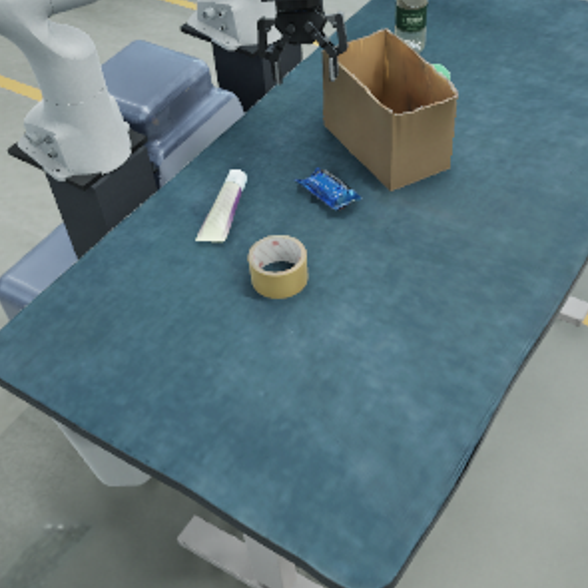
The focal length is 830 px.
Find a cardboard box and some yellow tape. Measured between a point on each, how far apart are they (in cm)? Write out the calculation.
Cardboard box: at (393, 90), depth: about 153.8 cm
Yellow tape: at (286, 252), depth: about 133.2 cm
Difference in the image plane: about 37.8 cm
Depth difference = 153.8 - 133.2 = 20.6 cm
Distance = sqrt(difference in the image plane^2 + depth difference^2) = sqrt(37.8^2 + 20.6^2) = 43.0 cm
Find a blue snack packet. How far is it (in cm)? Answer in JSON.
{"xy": [339, 194], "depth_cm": 139.6}
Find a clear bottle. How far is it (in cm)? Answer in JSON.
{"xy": [405, 6], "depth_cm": 162.7}
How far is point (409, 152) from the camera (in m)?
1.397
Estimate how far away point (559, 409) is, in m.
2.037
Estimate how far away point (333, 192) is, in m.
1.401
